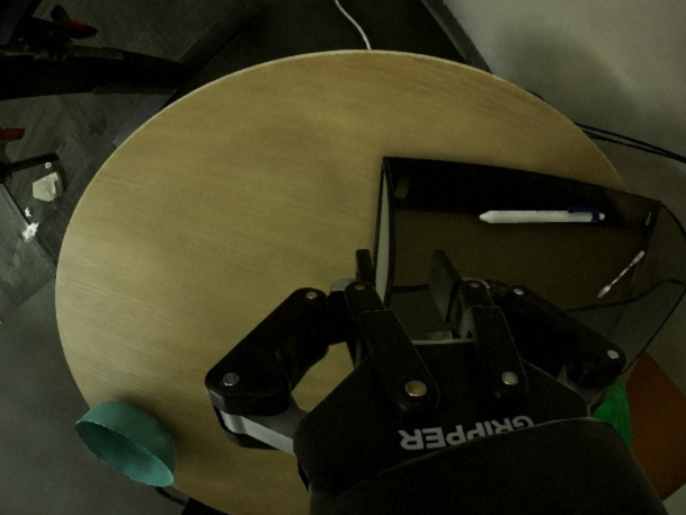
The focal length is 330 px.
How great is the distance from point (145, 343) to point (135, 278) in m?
0.088

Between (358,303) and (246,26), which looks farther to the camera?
(246,26)

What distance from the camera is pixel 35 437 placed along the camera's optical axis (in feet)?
2.014

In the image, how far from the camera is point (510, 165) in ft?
0.791

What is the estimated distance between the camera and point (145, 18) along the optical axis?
73.0cm

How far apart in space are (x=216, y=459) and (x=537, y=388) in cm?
52.3

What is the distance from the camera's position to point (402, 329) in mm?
94

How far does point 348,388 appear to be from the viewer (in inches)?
3.20

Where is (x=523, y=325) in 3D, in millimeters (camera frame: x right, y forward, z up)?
(79, 126, -29)

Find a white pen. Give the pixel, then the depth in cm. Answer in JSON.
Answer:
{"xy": [580, 216], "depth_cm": 24.5}

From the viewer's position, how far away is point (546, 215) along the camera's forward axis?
246mm

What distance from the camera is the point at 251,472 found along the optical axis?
0.444 metres

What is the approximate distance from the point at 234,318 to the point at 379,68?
0.257 meters

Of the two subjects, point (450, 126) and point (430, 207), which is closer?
point (450, 126)

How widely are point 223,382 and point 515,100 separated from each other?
27.2cm

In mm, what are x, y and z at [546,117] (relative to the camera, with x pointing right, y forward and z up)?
(172, 222, 118)

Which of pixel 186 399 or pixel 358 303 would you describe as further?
pixel 186 399

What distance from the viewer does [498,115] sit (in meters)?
0.224

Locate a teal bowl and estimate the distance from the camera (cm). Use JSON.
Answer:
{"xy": [142, 459], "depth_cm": 40.6}
